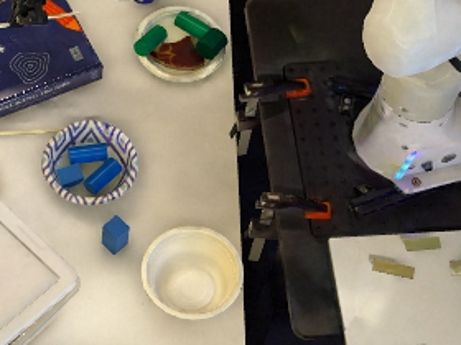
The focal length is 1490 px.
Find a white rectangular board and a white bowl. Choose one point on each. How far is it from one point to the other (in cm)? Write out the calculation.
White rectangular board: at (412, 314), depth ~ 215.4 cm
White bowl: at (185, 278), depth ~ 229.9 cm
Offset across the image ~ 34.1 cm
Depth offset = 229.9 - 215.4 = 14.5 cm
Straight-line distance = sqrt(offset across the image**2 + depth offset**2) = sqrt(34.1**2 + 14.5**2) = 37.1 cm
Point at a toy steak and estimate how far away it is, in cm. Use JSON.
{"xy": [190, 61], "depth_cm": 249.7}
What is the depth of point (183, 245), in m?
2.302
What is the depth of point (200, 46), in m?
2.493
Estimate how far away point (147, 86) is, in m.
2.475
